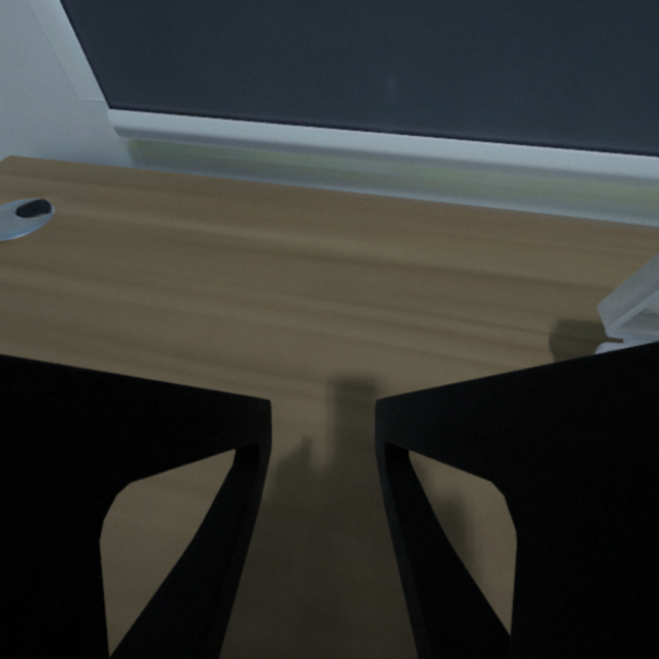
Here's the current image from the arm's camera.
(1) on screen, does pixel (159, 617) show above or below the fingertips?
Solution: below
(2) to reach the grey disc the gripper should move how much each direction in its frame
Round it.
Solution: 29 centimetres left / 11 centimetres up / 21 centimetres forward
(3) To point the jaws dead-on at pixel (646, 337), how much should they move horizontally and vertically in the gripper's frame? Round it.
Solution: 16 centimetres right / 2 centimetres up
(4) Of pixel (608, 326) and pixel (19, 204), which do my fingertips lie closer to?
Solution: pixel (608, 326)
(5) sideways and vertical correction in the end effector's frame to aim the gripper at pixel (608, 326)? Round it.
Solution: 14 centimetres right / 2 centimetres up
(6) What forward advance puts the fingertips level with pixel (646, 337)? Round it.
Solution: about 7 centimetres
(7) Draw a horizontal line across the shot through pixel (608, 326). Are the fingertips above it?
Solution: no
